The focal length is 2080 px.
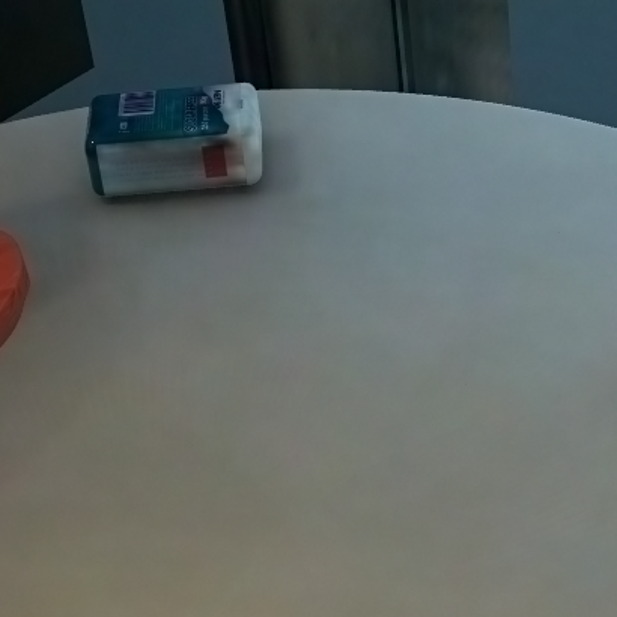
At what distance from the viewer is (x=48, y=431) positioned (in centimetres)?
102.6

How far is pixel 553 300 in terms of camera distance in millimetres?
1066

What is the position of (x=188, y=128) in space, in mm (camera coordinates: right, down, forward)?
(-66, -99, 1142)

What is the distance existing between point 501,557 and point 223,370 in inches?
7.47

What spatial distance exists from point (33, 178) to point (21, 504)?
0.861ft

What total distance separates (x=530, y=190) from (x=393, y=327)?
0.133m

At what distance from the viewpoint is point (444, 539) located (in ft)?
3.103

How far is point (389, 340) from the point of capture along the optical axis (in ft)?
3.457

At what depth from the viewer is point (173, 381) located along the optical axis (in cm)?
104.6

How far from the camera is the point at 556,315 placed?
105.7 cm

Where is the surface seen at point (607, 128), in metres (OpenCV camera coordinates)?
(0.170, -0.102, 1.176)

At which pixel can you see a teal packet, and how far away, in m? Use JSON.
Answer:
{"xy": [212, 128], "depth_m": 1.140}

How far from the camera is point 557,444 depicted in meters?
0.985

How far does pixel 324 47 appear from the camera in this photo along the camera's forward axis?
213.2 cm
